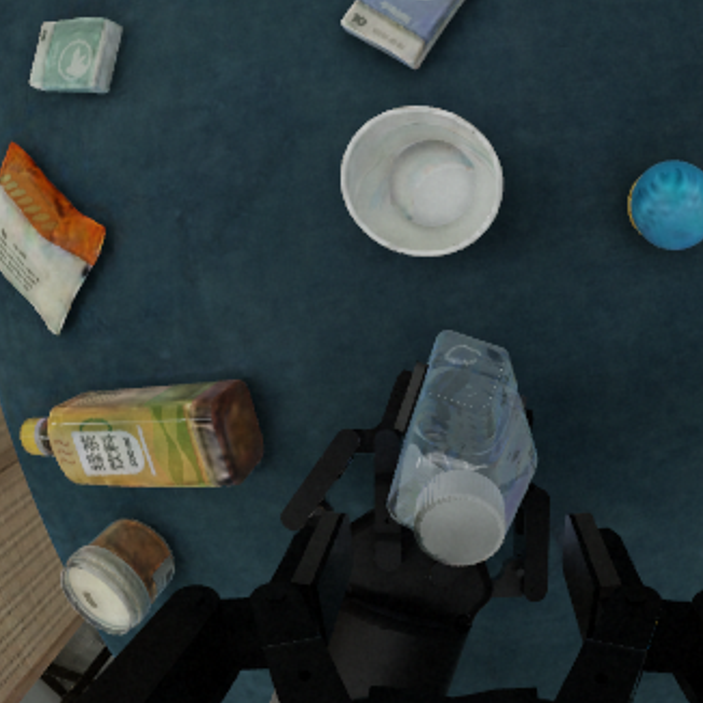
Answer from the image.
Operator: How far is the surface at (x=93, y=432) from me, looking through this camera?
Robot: The depth at the surface at (x=93, y=432) is 0.340 metres.
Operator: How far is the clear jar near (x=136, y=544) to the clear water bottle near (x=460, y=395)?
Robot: A straight line from the clear jar near (x=136, y=544) to the clear water bottle near (x=460, y=395) would be 0.318 metres long.
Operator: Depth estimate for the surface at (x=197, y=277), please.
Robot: The photo places the surface at (x=197, y=277) at a depth of 0.359 metres.
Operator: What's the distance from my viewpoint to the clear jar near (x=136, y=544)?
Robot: In camera coordinates, the clear jar near (x=136, y=544) has a depth of 0.398 metres.
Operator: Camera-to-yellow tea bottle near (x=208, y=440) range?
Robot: The estimated depth of the yellow tea bottle near (x=208, y=440) from the camera is 0.319 metres.
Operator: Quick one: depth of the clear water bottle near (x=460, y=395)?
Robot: The range from the camera to the clear water bottle near (x=460, y=395) is 0.216 metres.
